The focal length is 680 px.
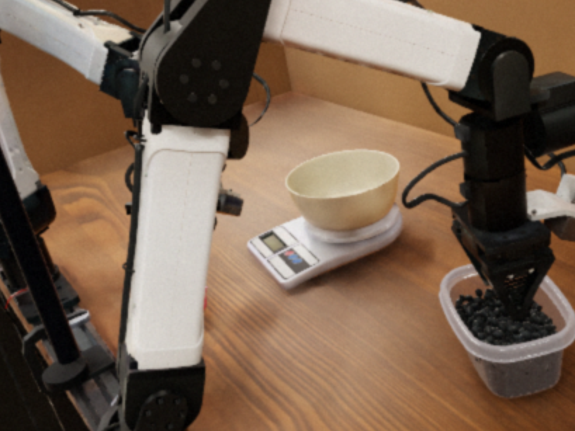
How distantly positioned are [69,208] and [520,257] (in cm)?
97.2

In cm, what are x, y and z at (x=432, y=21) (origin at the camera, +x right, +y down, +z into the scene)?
(11.3, -15.1, 52.1)

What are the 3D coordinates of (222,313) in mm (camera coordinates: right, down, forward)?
(-83, 129, 922)

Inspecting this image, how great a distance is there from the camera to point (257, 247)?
102.7cm

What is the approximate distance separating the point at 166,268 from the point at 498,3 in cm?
81.1

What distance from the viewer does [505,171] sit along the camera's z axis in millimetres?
596

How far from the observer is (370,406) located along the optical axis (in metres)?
0.71

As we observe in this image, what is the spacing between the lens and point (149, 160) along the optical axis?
0.50 meters

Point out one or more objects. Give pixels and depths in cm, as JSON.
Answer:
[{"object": "cream bowl", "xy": [335, 188], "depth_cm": 107.7}, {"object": "white kitchen scale", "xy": [301, 249], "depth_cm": 98.6}, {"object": "clear plastic container", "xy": [464, 281], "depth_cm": 75.9}]

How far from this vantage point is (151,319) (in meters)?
0.54

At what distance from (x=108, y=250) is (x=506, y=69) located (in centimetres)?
79.3

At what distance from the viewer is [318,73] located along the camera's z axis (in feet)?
5.45

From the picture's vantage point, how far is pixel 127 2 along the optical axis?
5.062 feet

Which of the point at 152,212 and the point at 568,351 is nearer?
the point at 152,212

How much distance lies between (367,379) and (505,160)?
0.29m

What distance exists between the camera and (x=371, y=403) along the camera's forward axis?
0.71 metres

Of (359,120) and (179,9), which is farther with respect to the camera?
(359,120)

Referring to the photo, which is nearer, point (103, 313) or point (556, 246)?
point (556, 246)
